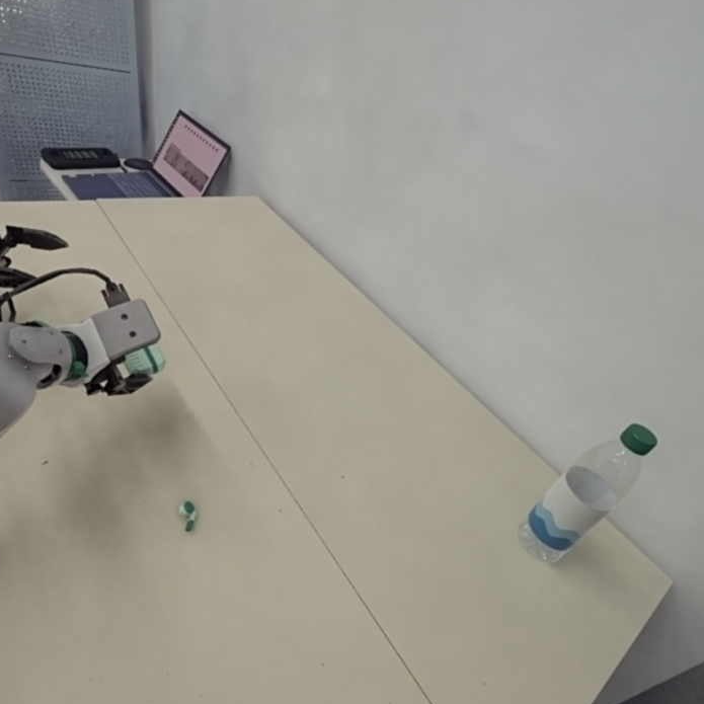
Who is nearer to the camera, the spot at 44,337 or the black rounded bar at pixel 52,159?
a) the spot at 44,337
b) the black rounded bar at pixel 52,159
a)
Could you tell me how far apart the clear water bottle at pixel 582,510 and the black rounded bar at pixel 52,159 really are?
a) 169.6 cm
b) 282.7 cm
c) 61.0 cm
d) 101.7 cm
a)
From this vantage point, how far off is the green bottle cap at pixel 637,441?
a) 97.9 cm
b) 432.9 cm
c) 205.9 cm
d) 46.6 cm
d)
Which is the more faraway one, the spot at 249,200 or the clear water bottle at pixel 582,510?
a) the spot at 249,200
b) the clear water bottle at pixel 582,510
a)
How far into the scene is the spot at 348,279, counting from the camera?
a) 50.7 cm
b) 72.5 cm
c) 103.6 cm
c)
